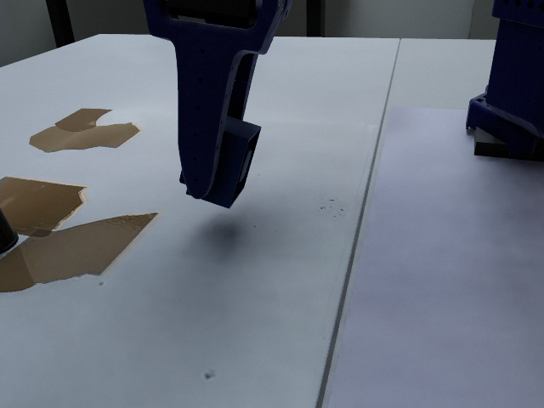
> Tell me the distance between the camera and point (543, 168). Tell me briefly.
From the viewpoint of this photo, point (543, 168) is 26.8cm away.
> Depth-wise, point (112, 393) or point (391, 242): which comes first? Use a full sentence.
In the depth comparison of point (112, 393) and point (391, 242), the closer one is point (112, 393).
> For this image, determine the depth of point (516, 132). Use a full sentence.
The distance from the camera to point (516, 132) comes out to 26.9cm.
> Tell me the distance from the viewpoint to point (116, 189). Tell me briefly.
From the viewpoint of this photo, point (116, 189) is 27.0cm away.
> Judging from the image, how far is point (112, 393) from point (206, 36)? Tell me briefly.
The real-world distance between point (112, 393) and point (206, 36) is approximately 12.0cm.
